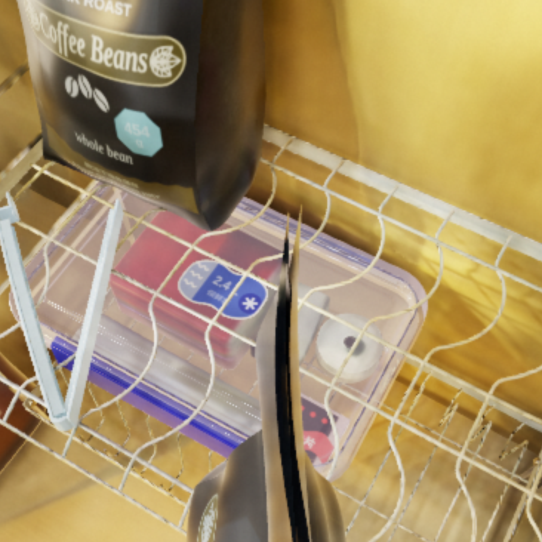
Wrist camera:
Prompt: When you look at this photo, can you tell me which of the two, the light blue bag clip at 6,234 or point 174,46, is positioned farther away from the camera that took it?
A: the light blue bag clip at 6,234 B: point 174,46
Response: A: the light blue bag clip at 6,234

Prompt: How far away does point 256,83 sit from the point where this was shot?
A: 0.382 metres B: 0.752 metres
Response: A: 0.382 metres

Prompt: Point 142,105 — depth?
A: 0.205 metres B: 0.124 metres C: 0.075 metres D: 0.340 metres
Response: D: 0.340 metres

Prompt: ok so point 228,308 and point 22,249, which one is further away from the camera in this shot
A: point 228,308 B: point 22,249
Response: B: point 22,249

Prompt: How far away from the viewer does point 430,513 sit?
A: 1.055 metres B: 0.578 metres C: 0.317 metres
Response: B: 0.578 metres

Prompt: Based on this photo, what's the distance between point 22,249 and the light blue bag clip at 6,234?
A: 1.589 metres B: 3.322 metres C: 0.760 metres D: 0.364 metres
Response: D: 0.364 metres

